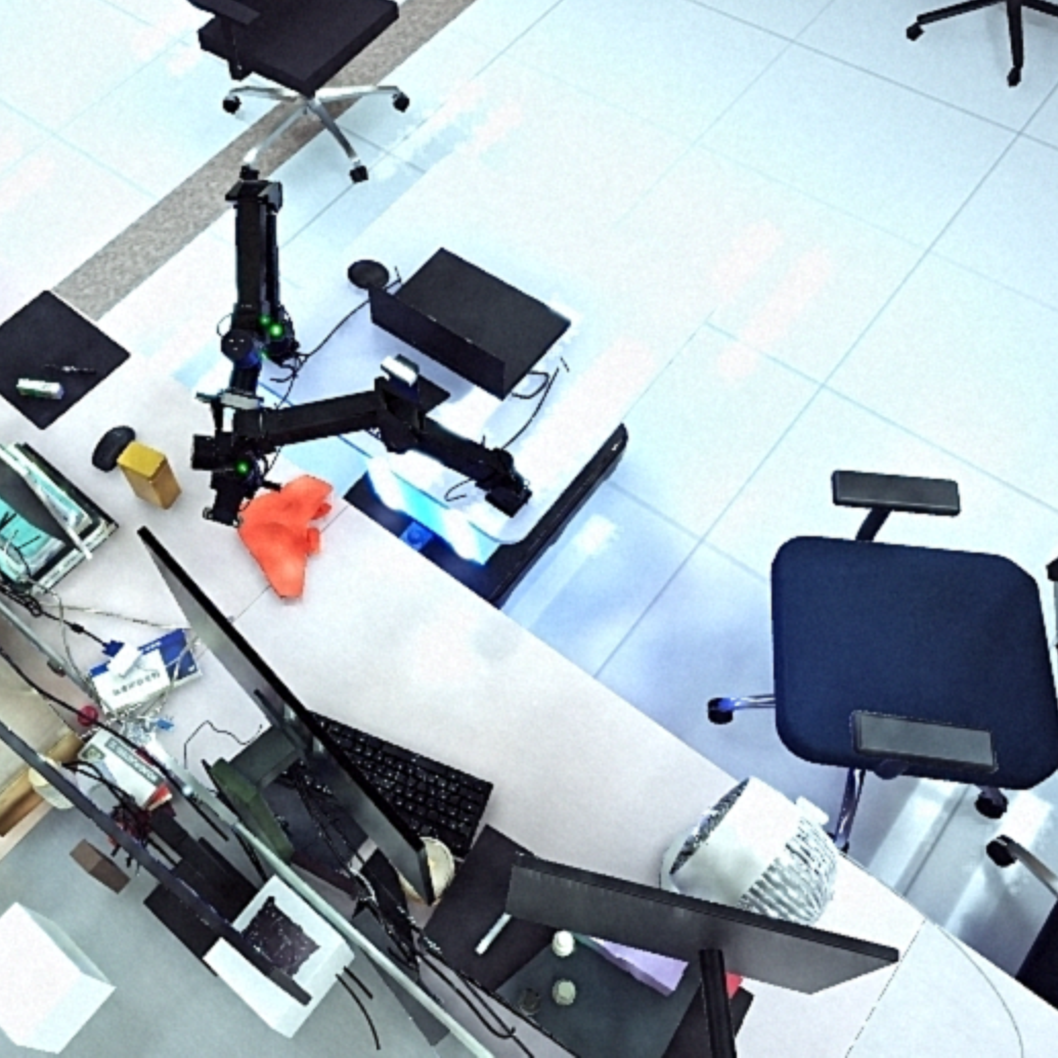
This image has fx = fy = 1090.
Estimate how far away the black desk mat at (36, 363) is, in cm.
239.2
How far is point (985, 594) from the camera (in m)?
2.234
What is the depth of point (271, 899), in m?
1.575
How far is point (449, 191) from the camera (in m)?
2.551
